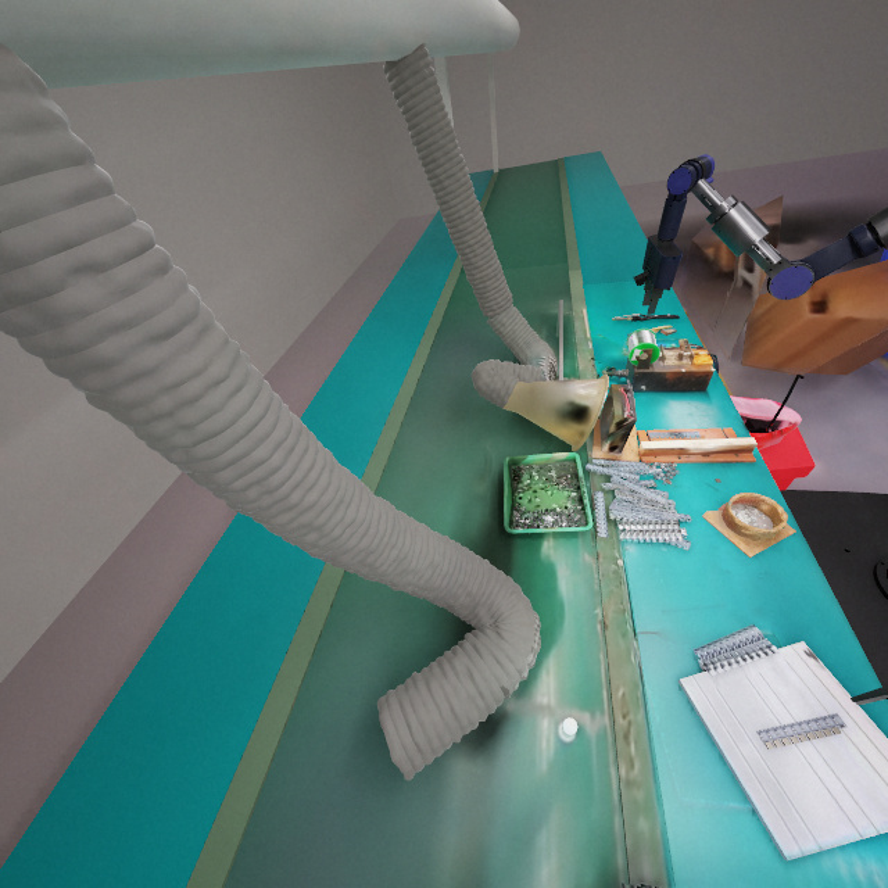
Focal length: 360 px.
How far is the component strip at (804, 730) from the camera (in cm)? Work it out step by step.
True size ≈ 10.8 cm
Opposite edges: (761, 740), (843, 722)
Apparent size = sqrt((843 - 761)^2 + (740 - 722)^2) = 84 px
Distance = focal length * true size / apparent size = 360 * 10.8 / 84 = 46.3 cm
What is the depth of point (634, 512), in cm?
71.1
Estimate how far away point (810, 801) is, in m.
0.424
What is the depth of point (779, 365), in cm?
160.8
